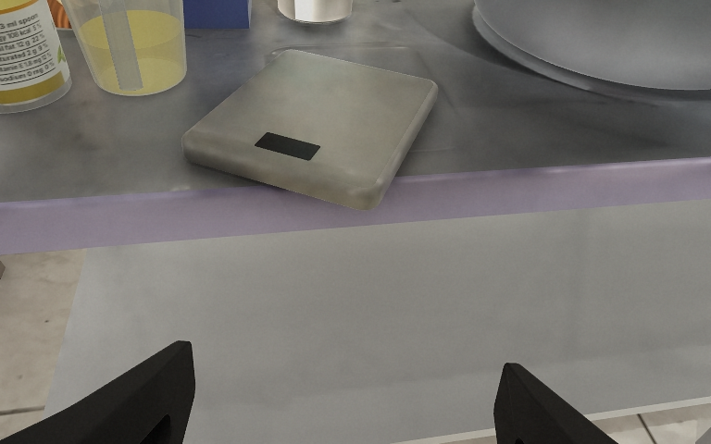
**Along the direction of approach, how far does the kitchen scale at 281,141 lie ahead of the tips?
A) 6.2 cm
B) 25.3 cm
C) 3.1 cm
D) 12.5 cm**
B) 25.3 cm

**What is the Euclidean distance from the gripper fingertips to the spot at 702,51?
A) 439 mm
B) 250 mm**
A) 439 mm

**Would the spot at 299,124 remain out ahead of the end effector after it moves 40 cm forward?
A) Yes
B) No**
B) No

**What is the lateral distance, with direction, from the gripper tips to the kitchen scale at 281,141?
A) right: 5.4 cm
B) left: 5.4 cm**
B) left: 5.4 cm

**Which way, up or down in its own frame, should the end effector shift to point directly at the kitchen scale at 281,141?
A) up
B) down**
B) down

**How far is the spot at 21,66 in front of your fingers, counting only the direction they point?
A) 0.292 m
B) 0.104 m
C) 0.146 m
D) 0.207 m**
A) 0.292 m

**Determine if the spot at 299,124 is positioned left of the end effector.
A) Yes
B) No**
A) Yes

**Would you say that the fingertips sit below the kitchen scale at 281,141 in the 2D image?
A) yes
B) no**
A) yes

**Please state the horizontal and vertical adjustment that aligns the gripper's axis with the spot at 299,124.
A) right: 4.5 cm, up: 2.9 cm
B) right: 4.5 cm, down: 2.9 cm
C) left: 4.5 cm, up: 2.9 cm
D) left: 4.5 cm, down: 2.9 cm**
D) left: 4.5 cm, down: 2.9 cm

